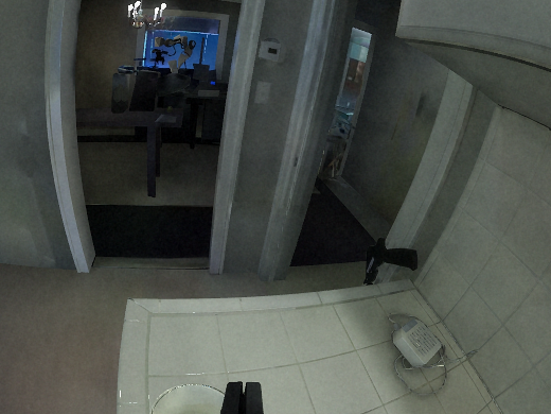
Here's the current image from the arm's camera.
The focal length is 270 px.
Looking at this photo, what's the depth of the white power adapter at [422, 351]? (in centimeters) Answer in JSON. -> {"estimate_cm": 38.0}
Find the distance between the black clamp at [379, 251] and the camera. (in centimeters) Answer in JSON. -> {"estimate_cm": 58.7}
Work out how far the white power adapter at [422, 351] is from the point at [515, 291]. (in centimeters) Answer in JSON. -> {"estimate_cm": 20.7}
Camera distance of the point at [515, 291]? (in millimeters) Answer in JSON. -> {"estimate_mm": 337}
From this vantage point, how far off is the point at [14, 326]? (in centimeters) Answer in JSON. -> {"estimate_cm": 89.6}
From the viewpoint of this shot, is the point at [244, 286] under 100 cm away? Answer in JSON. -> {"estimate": false}
